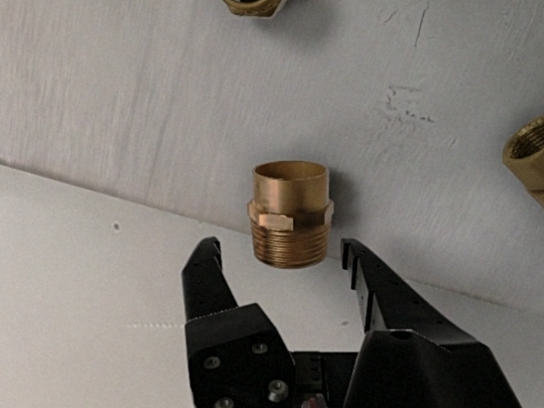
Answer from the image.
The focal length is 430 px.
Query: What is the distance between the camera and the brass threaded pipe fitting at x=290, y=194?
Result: The camera is separated from the brass threaded pipe fitting at x=290, y=194 by 16.0 centimeters.
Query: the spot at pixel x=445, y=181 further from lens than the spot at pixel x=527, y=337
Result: no
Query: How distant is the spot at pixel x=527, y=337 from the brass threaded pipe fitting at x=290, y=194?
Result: A string stretched from the brass threaded pipe fitting at x=290, y=194 to the spot at pixel x=527, y=337 would measure 15.4 centimeters.
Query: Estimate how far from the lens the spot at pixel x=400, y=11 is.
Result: In this image, the depth of the spot at pixel x=400, y=11 is roughly 16.6 centimeters.
